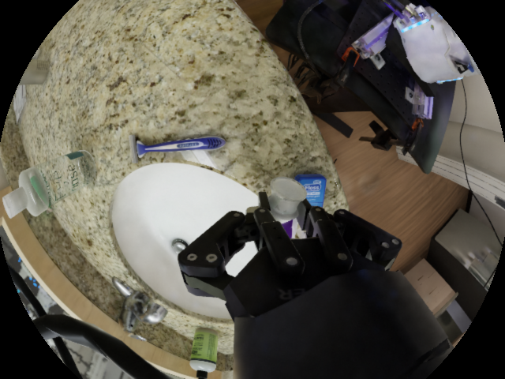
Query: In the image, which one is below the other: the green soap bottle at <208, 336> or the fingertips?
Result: The green soap bottle at <208, 336>
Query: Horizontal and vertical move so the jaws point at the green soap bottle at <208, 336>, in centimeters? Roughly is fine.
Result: 14 left and 40 down
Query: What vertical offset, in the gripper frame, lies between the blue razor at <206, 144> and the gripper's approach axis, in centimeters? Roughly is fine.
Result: 5 up
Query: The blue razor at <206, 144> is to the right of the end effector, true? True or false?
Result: False
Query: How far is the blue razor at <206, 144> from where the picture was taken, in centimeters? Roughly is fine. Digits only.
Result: 19
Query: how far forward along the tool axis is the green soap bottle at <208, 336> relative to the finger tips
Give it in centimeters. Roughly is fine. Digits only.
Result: 2
